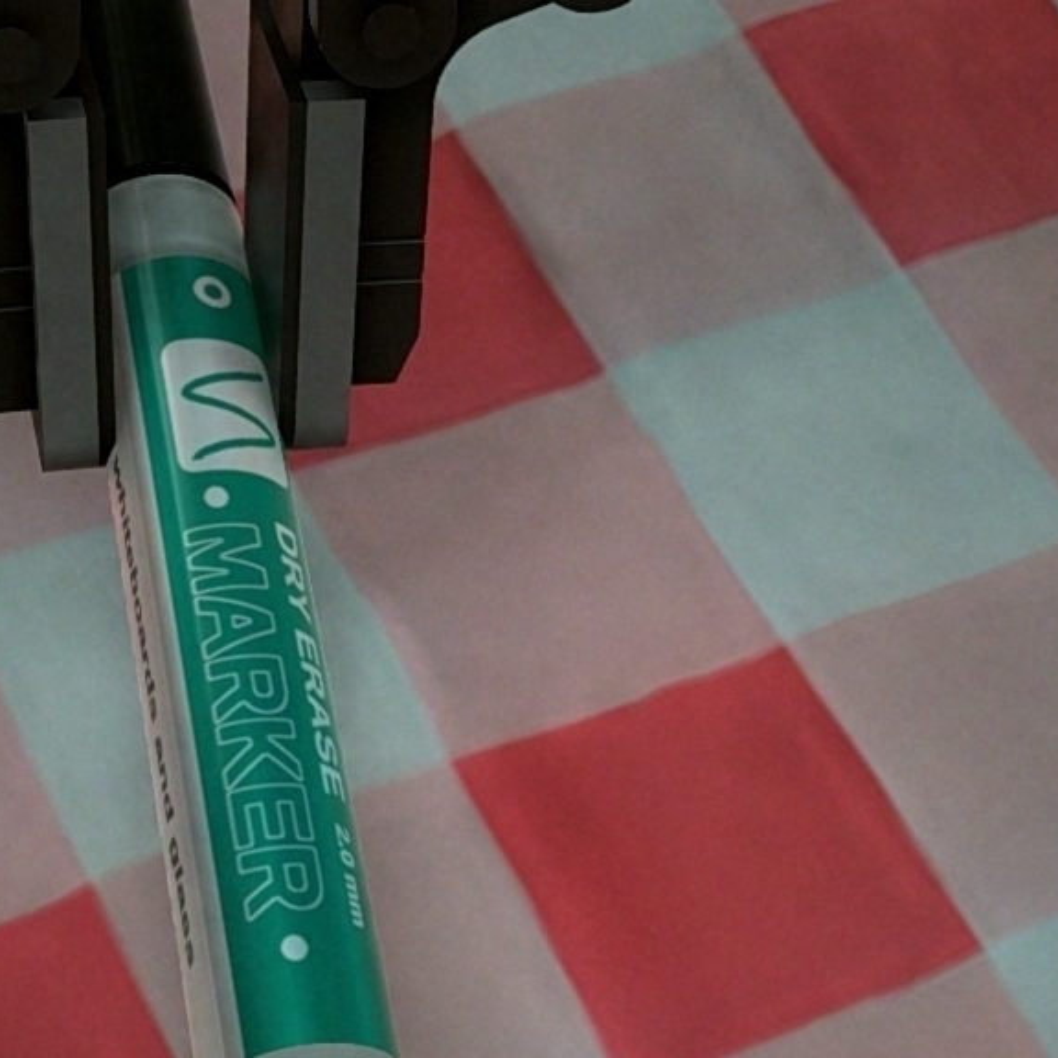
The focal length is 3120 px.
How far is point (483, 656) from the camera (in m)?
0.335
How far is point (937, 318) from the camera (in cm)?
36.8
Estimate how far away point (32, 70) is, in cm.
25.8
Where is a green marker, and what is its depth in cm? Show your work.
Position in the image: (292, 834)
Edge pixels: (132, 643), (315, 608)
Size in the image = sqrt((315 - 132)^2 + (643 - 608)^2) = 186 px
True size: about 1.6 cm
Distance = focal length * true size / size in the image = 3120 * 1.6 / 186 = 26.8 cm
